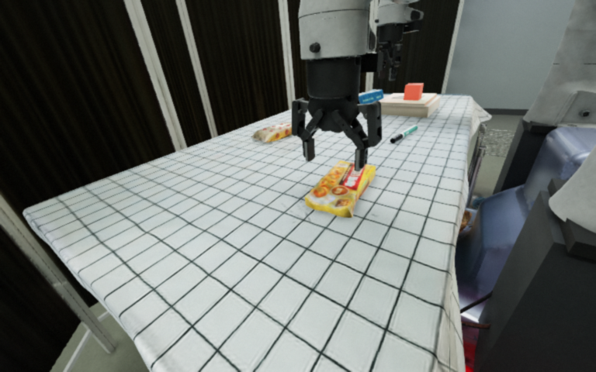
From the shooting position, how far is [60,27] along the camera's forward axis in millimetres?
639

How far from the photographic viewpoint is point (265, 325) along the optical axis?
0.221 metres

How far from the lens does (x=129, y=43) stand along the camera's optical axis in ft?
2.514

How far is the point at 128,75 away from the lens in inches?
30.86

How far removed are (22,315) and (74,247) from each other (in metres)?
0.567

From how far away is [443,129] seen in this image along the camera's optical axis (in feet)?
2.233

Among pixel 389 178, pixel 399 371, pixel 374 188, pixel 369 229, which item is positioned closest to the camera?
pixel 399 371

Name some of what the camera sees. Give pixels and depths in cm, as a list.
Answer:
- yellow snack box (348, 184): 40.5 cm
- snack packet (278, 129): 72.1 cm

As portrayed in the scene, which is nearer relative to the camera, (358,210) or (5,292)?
(358,210)

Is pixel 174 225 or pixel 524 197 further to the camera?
pixel 524 197

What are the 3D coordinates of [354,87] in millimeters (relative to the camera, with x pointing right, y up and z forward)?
(76, 133, 318)

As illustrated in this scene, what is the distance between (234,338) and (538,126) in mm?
820

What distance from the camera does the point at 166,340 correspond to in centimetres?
21.6

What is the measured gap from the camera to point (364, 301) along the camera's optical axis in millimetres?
234

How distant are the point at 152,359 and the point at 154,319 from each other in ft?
0.129

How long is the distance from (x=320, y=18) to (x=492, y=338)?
56.9 cm

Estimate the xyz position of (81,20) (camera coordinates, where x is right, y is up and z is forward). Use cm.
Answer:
(-61.1, 46.7, 66.7)

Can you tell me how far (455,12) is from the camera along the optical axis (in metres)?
1.394
